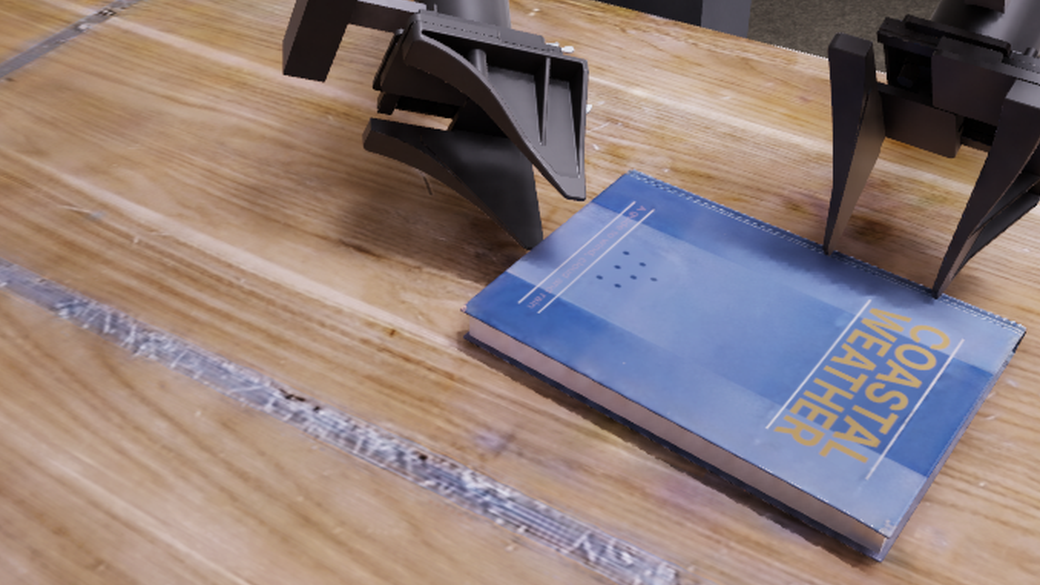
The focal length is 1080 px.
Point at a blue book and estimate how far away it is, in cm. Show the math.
Location: (790, 329)
Opposite edges: (554, 230), (955, 446)
Size in the image = √((955 - 554)² + (446 - 230)²) = 455 px
True size ≈ 24.4 cm
Depth = focal length × true size / size in the image = 1080 × 24.4 / 455 = 57.9 cm
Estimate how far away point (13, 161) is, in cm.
74.6
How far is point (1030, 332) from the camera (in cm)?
58.3
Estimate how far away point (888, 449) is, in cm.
49.9
